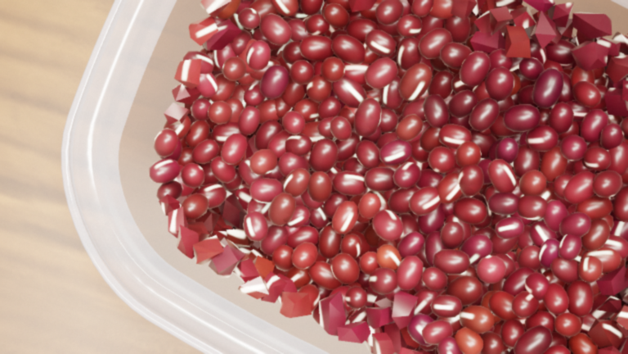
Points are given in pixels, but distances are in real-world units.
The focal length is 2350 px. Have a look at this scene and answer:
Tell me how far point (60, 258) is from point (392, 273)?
9.4 centimetres

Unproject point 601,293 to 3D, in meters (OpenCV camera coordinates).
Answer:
(0.066, 0.027, 0.538)

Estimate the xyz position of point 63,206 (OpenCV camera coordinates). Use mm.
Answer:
(-63, 8, 592)

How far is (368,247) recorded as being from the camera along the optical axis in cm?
55.8

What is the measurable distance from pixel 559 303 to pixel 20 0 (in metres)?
0.163

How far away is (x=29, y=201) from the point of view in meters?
0.592

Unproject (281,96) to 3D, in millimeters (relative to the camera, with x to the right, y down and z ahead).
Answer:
(-8, -19, 563)

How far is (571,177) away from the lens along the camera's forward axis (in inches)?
21.22

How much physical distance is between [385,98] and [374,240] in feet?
0.110

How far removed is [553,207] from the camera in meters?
0.538

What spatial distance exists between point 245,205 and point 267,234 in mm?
18

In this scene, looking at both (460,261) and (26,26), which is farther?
(26,26)

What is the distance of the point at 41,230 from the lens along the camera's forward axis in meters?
0.592

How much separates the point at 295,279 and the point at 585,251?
0.069 m

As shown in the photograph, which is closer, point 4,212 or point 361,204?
point 361,204

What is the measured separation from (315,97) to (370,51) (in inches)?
0.66

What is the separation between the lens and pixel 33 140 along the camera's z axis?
594mm

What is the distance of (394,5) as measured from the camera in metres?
0.550

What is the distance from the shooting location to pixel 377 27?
1.821 feet

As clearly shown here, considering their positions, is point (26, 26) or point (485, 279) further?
point (26, 26)

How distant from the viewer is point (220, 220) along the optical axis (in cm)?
57.4
